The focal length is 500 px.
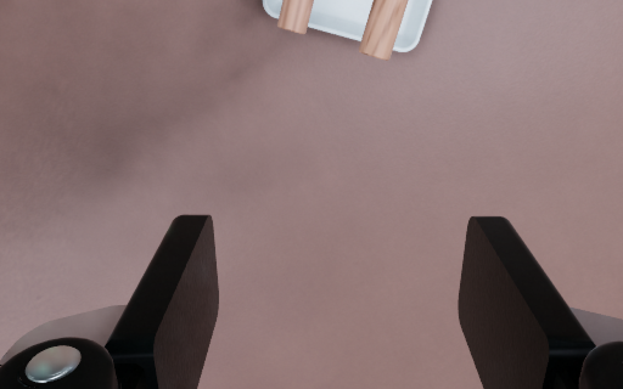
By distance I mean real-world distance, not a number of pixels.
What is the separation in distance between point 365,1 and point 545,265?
25.2cm

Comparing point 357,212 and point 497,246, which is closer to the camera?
point 497,246

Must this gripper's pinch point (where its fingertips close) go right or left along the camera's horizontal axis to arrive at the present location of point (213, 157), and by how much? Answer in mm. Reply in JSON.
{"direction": "left", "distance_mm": 78}

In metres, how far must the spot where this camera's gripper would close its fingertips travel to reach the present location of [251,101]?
0.279

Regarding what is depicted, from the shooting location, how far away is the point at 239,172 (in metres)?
0.382

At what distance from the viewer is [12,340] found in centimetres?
44.0

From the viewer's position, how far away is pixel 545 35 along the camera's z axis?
0.346 m

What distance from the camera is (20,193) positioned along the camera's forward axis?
389mm

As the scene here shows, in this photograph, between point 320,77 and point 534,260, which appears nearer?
point 534,260

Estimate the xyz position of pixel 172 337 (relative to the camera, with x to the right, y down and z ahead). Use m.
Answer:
(-0.018, 0.019, 0.067)

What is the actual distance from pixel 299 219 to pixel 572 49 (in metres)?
0.229

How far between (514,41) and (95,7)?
0.286 metres

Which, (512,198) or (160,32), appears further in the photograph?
(512,198)

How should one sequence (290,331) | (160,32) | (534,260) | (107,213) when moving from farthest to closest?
(290,331) > (107,213) > (160,32) > (534,260)

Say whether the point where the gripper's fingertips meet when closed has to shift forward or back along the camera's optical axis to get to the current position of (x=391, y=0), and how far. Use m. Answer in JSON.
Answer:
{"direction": "forward", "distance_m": 0.109}

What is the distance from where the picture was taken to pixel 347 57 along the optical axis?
0.352 metres

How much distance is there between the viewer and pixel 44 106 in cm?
36.5

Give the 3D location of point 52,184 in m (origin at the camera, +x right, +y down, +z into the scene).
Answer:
(-0.198, -0.008, 0.386)

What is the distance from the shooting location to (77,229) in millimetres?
400

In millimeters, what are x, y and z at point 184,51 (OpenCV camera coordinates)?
(-88, -99, 351)

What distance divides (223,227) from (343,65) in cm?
15.6

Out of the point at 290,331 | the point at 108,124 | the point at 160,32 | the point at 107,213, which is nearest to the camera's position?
the point at 160,32

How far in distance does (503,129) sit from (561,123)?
4.2 centimetres

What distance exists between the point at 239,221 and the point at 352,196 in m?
0.091

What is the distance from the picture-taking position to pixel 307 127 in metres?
0.369

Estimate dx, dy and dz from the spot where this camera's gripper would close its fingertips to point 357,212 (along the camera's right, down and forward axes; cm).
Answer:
(3.1, 0.3, 29.5)

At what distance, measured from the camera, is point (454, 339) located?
435 mm
